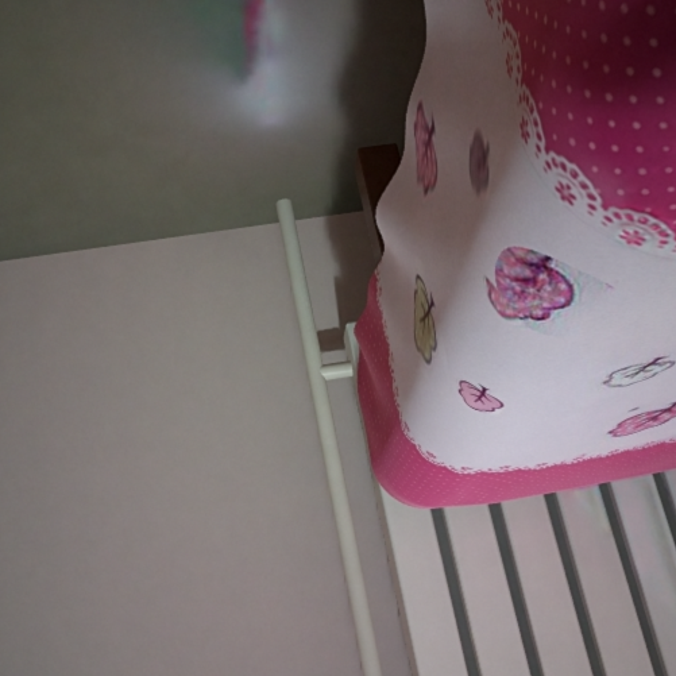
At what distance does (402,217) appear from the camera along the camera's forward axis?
0.71 metres

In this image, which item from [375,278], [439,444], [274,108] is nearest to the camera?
[439,444]

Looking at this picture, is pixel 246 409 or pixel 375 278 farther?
pixel 246 409

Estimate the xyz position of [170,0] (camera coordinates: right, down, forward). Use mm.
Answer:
(-181, -363, 887)

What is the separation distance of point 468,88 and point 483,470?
1.461 feet

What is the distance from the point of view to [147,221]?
1.29 m

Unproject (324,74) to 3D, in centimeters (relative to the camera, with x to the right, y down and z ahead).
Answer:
(-1.7, -33.4, 104.9)

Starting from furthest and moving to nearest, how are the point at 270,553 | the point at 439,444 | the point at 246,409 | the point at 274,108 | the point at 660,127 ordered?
the point at 246,409 → the point at 270,553 → the point at 274,108 → the point at 439,444 → the point at 660,127

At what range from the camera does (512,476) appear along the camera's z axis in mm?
882

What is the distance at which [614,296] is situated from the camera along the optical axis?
1.522 feet

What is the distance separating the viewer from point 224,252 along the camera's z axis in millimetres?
1345

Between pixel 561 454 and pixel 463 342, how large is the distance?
10.25 inches

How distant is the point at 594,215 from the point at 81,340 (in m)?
1.02

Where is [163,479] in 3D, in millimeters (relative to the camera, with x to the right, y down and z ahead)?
(-260, 212, 1200)

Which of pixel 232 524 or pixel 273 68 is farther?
pixel 232 524

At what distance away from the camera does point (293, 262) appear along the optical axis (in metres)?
1.27

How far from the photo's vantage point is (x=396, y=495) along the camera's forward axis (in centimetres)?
107.1

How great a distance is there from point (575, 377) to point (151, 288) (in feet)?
2.87

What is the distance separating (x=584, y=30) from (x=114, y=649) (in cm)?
104.1

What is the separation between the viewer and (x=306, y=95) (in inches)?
42.48

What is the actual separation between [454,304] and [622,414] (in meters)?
0.21

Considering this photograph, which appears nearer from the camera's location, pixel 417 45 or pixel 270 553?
pixel 417 45

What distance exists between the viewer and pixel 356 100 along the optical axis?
1.11 m
